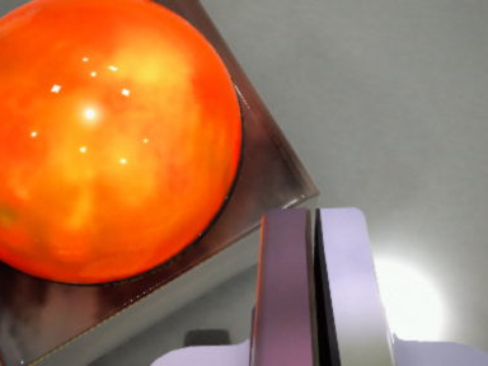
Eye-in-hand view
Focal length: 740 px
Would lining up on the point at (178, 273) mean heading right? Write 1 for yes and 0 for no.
0

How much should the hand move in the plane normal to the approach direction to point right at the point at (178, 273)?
0.034m left; 0.062m down

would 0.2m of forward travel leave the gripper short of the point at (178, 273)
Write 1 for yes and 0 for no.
0

